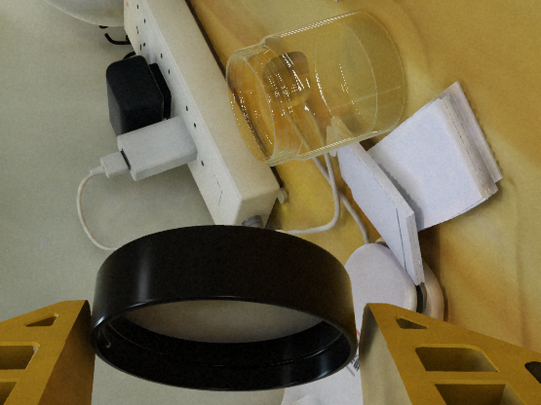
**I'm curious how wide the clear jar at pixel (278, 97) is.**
Roughly 4.7cm.

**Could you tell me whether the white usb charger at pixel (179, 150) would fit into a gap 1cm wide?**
No.

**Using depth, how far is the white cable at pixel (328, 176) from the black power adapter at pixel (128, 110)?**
Roughly 16.0cm.

